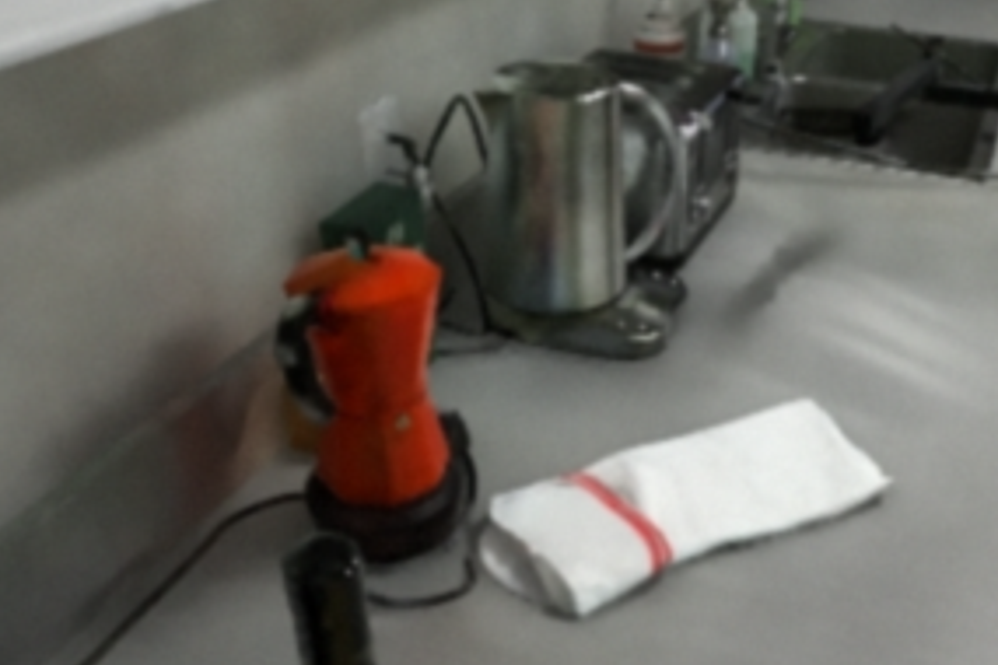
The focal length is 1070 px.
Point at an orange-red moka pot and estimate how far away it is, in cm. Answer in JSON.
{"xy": [383, 330], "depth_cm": 74.2}
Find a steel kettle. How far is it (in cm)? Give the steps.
Position in the image: (569, 218)
Edges: (572, 60), (586, 311)
Span in the image = √((586 − 572)² + (311 − 60)²) = 251 px
Physical span ≈ 24.8 cm
Distance from the camera = focal length × physical span ÷ span in the image = 1070 × 24.8 ÷ 251 = 105.7 cm
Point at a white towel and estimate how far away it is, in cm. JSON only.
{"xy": [702, 505], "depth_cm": 89.2}
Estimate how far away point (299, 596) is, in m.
0.396
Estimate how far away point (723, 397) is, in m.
1.054
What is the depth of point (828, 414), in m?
1.033
